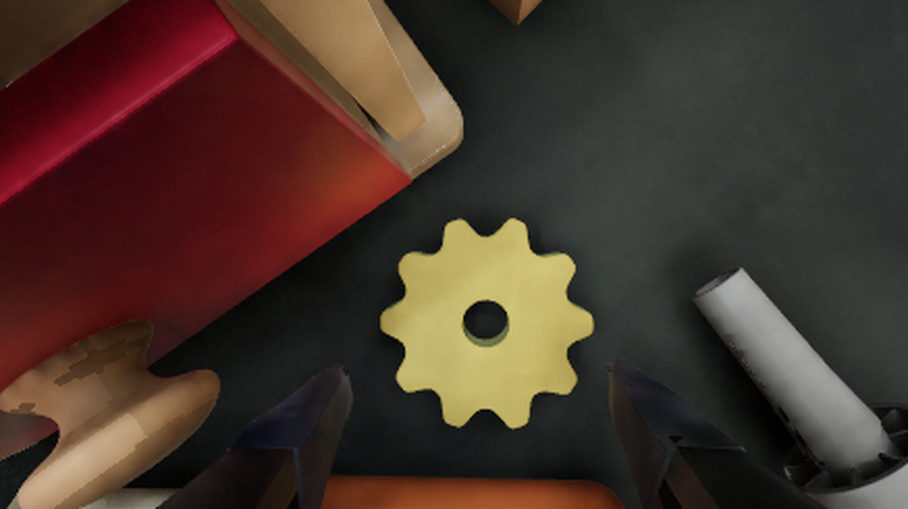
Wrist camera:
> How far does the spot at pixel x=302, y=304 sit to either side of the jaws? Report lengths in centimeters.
Left: 4.7 centimeters.
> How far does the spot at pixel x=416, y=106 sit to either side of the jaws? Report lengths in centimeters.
Left: 1.3 centimeters.
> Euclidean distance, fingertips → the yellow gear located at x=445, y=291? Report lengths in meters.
0.020 meters.
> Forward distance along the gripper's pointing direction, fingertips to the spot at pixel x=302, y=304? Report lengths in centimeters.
2.0 centimeters.
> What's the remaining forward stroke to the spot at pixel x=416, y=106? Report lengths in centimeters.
2.5 centimeters.
